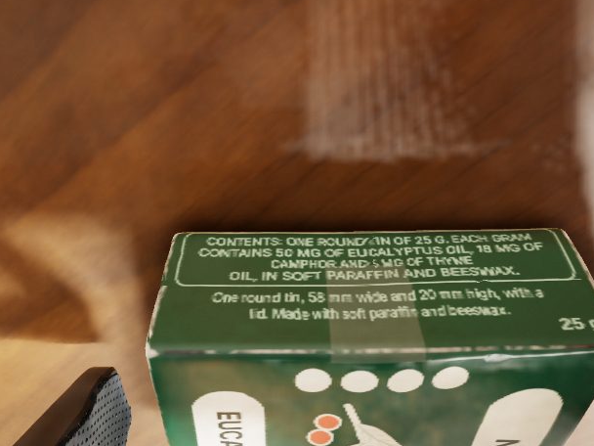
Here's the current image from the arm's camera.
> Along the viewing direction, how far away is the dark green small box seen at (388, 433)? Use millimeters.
81 mm.
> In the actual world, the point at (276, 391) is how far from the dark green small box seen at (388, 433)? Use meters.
0.019 m.
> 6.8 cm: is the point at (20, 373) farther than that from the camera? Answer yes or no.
Yes.
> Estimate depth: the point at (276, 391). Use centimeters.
7.4 cm.
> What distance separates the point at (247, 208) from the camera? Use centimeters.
8.8 cm.
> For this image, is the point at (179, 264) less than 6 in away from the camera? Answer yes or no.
Yes.
